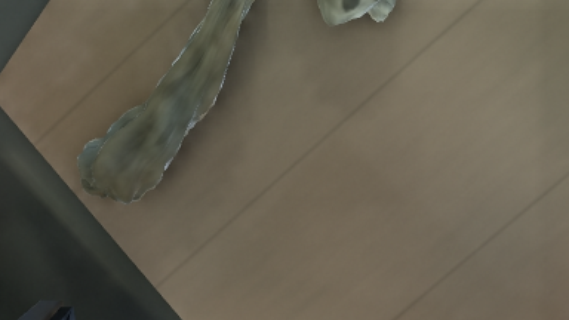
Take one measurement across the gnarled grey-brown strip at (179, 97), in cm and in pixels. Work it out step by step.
Actual size ≈ 11.5 cm
Edges: (94, 195), (238, 31)
Apparent size = √((238 - 94)² + (195 - 31)²) = 218 px
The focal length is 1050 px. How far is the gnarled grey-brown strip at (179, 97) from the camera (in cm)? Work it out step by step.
Distance from the camera = focal length × actual size / apparent size = 1050 × 11.5 / 218 = 55.4 cm
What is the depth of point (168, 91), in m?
0.537
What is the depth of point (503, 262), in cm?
60.0
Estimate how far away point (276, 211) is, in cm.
59.6
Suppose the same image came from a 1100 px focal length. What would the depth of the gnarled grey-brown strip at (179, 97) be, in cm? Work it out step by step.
Distance from the camera = focal length × actual size / apparent size = 1100 × 11.5 / 218 = 58.0 cm
